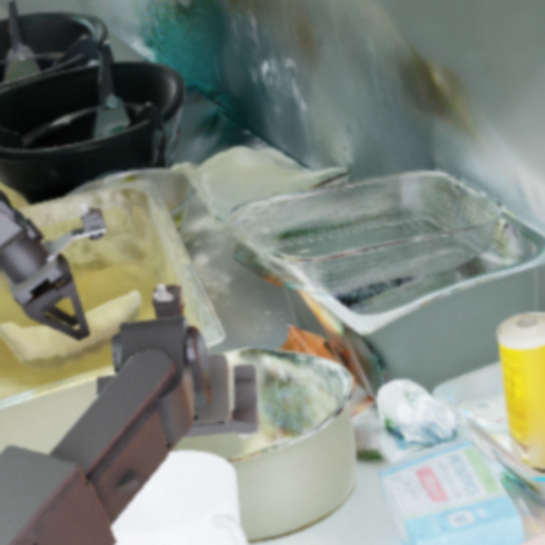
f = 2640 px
(1) please estimate depth for the rectangular grey container seen at (x=376, y=210)
Solution: 3.14 m
(2) What's the depth of the blue glove box seen at (x=422, y=498) in this frame?
Solution: 2.70 m
(3) How far off is the yellow cylinder seen at (x=522, y=394) from whoever took this picture?
Solution: 2.73 m
(4) Need to know the nearer one: the point at (x=448, y=427) or the point at (x=9, y=462).
Solution: the point at (x=9, y=462)
